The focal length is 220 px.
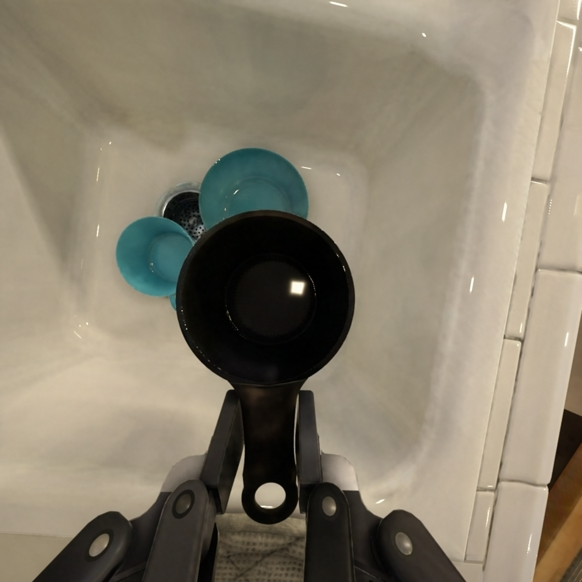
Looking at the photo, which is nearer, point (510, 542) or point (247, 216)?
point (247, 216)

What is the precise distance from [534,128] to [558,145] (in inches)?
0.90

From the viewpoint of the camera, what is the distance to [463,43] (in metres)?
0.170

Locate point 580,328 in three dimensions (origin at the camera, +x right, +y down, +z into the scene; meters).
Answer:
(1.539, 0.199, 1.169)

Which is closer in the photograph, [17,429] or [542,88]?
[542,88]

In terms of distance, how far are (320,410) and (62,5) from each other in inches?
17.94

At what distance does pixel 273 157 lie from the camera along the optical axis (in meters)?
0.297

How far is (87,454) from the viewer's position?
16.1 cm

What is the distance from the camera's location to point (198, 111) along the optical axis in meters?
0.285

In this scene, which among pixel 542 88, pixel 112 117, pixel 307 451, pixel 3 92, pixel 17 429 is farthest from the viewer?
pixel 112 117

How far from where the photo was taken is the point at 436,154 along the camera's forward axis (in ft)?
0.647

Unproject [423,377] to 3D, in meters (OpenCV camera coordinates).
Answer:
(0.103, 0.067, 0.171)

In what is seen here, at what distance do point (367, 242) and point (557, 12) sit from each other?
213 mm

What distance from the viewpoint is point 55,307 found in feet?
0.953

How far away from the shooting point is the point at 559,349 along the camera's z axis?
0.157 m

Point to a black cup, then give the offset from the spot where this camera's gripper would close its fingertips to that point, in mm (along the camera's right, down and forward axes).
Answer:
[258,276], offset (-13, -65, 46)

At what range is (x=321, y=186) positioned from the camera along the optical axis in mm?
340

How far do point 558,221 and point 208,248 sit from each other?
0.775ft
